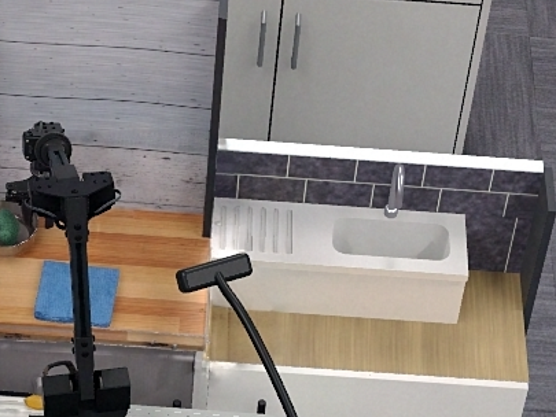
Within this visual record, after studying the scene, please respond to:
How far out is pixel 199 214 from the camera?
2.94 m

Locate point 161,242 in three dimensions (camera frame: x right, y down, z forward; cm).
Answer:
(-16.6, 4.8, 289.1)

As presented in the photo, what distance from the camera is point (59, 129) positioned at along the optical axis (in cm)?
267.0

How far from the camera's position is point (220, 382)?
2911 millimetres

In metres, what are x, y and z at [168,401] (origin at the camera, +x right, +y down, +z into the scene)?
(-0.156, 0.273, 2.879)

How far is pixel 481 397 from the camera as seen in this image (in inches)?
115.02

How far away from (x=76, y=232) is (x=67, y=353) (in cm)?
42.0

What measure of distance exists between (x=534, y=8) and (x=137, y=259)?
1667mm

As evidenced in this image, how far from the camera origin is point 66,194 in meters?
2.42

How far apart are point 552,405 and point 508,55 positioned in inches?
36.15

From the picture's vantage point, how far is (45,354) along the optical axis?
2.81 metres

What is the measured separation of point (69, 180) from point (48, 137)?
0.583 ft

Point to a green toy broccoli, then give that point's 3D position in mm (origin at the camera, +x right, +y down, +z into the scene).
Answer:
(8, 222), at (-376, 20, 2833)

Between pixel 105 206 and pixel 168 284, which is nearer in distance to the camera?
pixel 105 206

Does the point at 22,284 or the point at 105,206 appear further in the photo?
the point at 22,284

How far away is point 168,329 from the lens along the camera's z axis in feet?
9.11

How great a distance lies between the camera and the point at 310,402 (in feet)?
9.64
